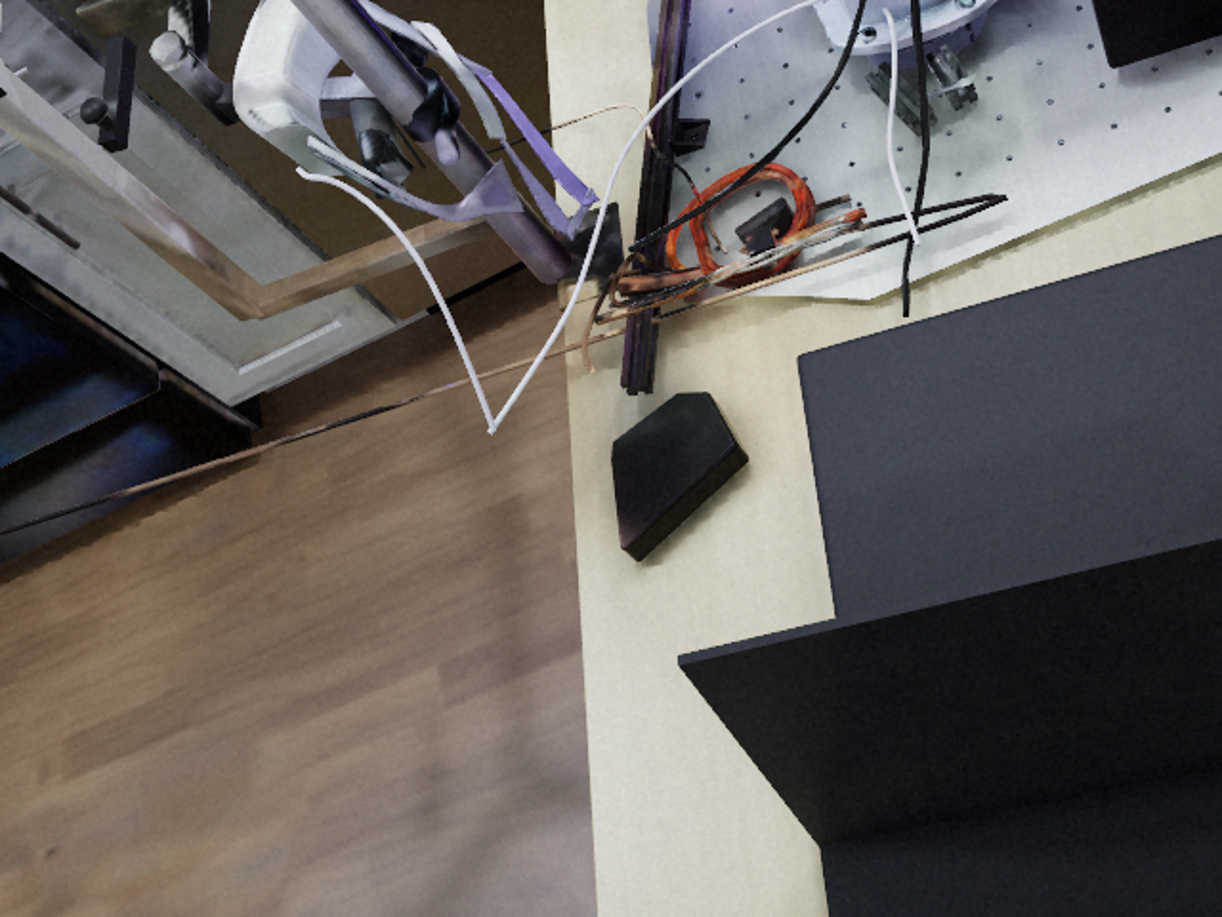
The real width of the black power brick is roughly 109 millimetres.
The camera is separated from the orange cord at (804, 228) by 1236 millimetres.
